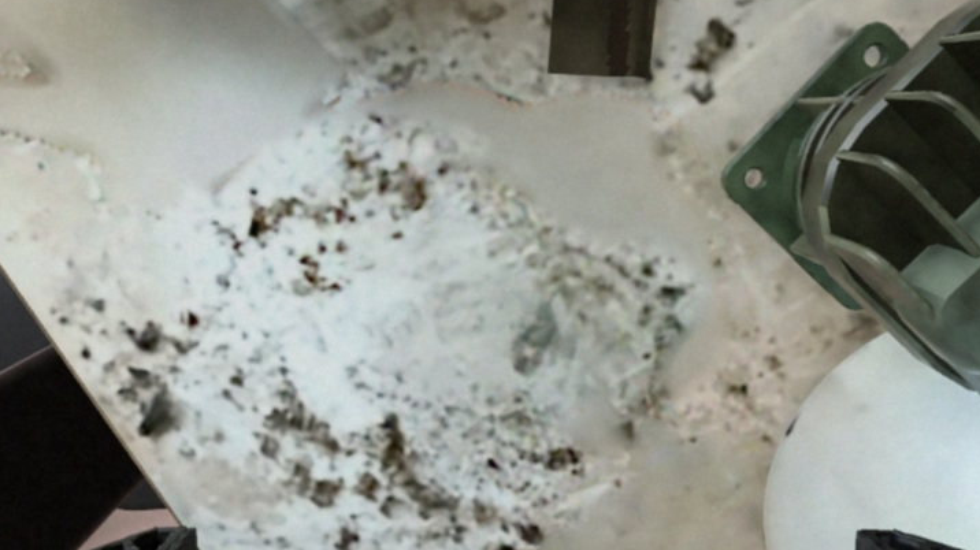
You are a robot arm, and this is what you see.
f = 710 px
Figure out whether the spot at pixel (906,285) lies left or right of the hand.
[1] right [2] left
1
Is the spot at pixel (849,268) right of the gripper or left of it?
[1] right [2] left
1
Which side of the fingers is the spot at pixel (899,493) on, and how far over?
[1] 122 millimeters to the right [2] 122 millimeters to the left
1
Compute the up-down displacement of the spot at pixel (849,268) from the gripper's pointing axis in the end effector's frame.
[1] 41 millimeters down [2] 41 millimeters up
2
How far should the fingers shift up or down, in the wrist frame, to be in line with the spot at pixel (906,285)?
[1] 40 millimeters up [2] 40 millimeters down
1
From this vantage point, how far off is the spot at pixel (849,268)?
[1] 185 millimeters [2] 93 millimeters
1
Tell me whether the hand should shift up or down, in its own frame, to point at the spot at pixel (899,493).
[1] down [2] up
1
